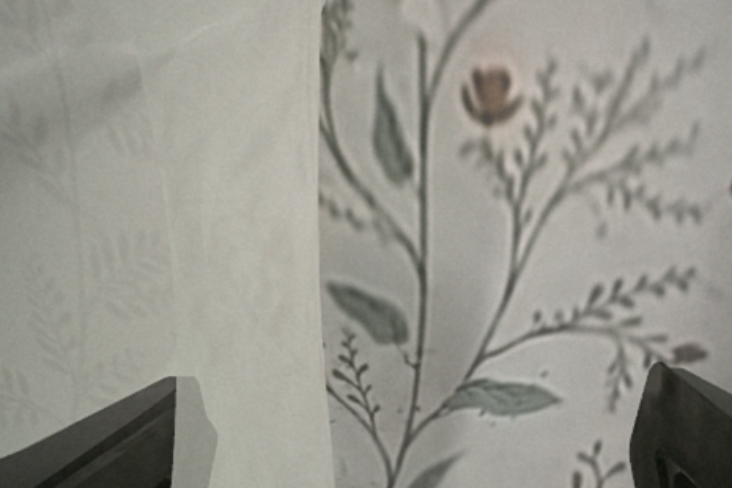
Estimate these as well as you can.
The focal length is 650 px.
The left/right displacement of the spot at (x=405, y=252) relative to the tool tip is 0.005 m left.
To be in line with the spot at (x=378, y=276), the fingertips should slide 0.011 m left.
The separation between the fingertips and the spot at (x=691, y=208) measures 0.082 m.
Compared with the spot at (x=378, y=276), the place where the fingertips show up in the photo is lower.
